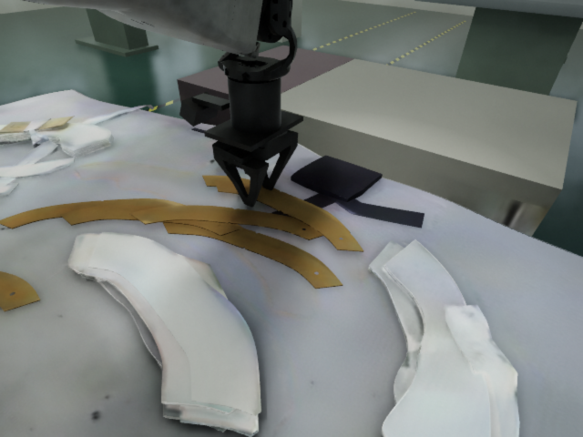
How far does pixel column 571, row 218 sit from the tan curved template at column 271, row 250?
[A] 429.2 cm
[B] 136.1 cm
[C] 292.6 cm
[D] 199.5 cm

[D]

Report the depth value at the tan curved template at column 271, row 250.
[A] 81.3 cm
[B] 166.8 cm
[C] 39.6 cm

[C]

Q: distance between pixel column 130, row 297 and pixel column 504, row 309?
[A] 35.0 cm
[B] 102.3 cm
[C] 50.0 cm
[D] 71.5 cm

[A]

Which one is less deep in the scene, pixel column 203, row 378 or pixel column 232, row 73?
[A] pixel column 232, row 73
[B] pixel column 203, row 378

[B]

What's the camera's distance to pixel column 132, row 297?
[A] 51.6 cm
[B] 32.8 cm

[B]

